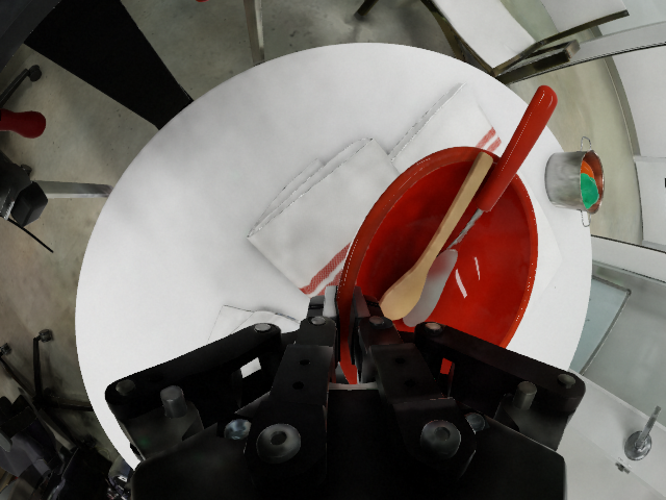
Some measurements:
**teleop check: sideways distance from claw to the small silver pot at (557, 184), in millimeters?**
right 315 millimeters

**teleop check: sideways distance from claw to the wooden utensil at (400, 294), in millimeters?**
right 37 millimeters

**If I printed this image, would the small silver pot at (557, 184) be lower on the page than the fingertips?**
no

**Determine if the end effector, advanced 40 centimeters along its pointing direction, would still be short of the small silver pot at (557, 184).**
no

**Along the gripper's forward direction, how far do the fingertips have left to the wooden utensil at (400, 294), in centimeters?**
3.3 centimeters

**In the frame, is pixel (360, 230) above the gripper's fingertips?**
yes

